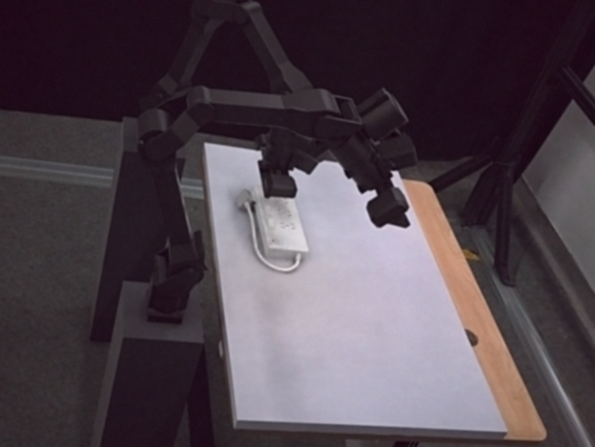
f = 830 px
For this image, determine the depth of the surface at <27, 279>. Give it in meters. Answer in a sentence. It's about 2.30 m away.
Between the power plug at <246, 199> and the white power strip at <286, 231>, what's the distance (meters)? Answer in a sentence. I get 0.12 m.
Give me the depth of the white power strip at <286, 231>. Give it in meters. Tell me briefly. 1.72 m.
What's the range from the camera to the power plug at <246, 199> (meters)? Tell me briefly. Roughly 1.75 m from the viewpoint.
